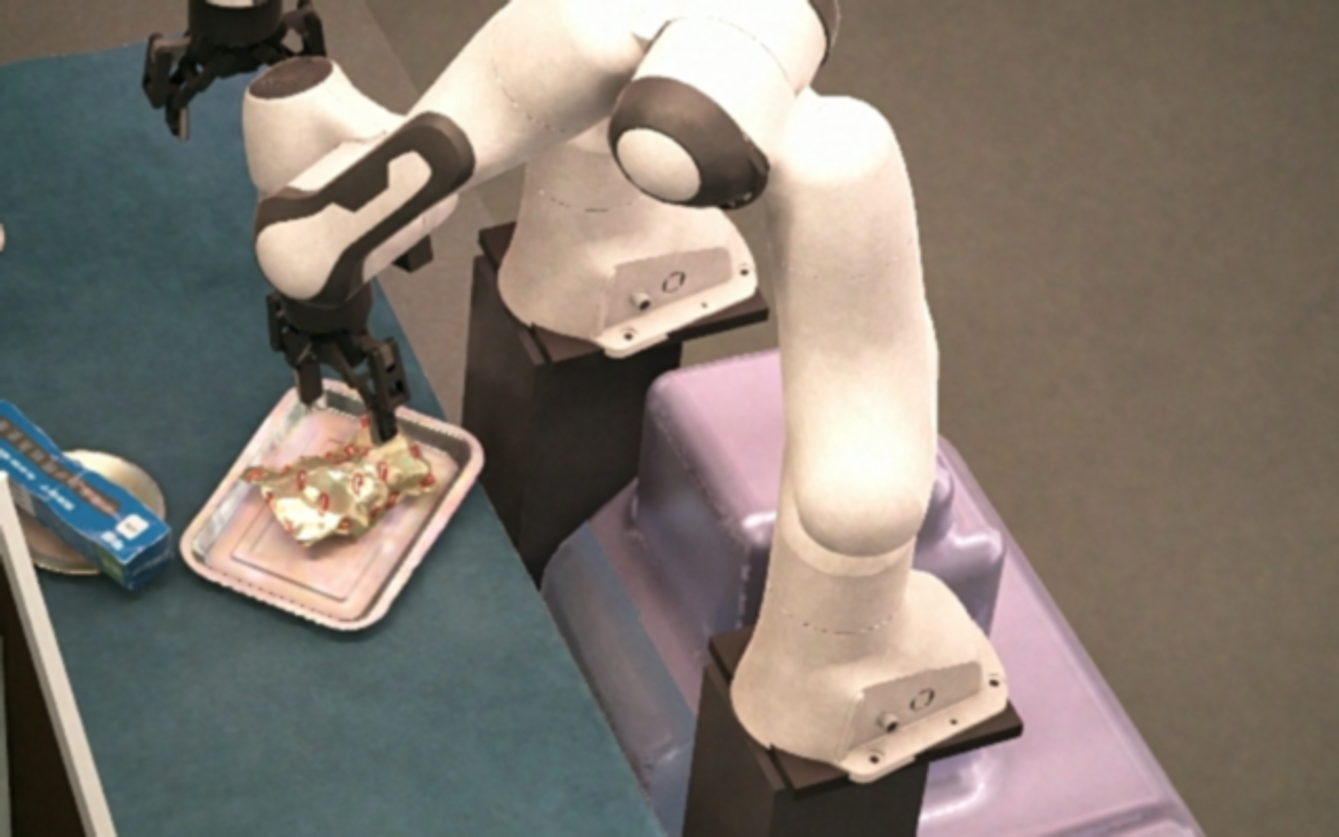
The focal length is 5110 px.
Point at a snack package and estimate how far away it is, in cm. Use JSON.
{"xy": [362, 478], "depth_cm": 419.2}
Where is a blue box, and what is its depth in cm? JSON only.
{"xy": [114, 519], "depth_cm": 411.8}
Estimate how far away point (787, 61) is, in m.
3.658
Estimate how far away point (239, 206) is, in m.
4.468
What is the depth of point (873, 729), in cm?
406.3
